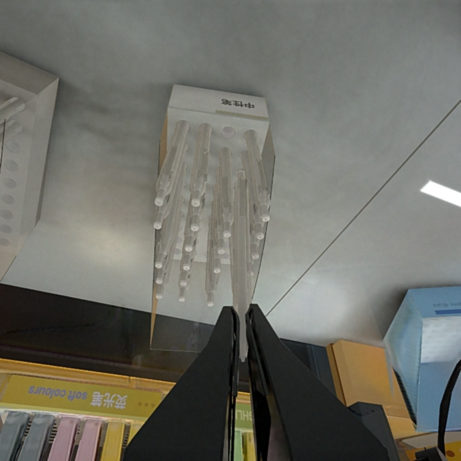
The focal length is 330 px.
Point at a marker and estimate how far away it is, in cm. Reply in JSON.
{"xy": [68, 433], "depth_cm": 36.3}
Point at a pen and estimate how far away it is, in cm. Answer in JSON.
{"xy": [198, 183], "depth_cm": 18.4}
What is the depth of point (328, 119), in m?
0.289
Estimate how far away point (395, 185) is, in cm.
34.2
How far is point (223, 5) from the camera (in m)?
0.229
